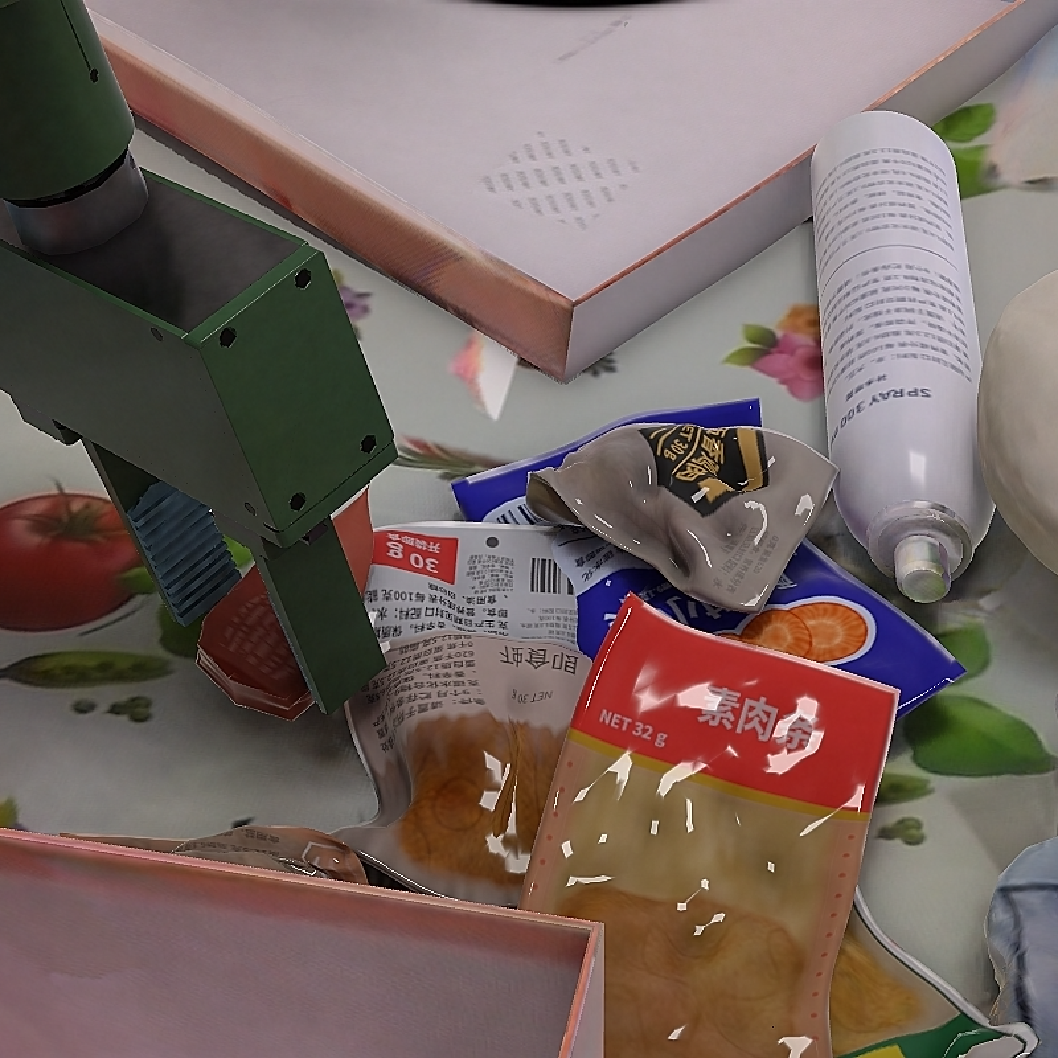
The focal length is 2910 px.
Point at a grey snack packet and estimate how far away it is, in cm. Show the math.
Location: (750, 512)
Edges: (593, 440), (797, 546)
Span in the image = sqrt((797 - 593)**2 + (546 - 440)**2) = 230 px
Actual span ~ 7.4 cm
Distance = focal length * actual span / span in the image = 2910 * 7.4 / 230 = 93.6 cm
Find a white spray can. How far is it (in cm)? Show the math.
Location: (888, 180)
Edges: (822, 364), (979, 349)
Span in the image = sqrt((979 - 822)**2 + (364 - 349)**2) = 158 px
Actual span ~ 5.1 cm
Distance = focal length * actual span / span in the image = 2910 * 5.1 / 158 = 93.9 cm
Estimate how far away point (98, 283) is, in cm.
74.5
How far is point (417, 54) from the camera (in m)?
1.147
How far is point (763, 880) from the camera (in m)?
0.797
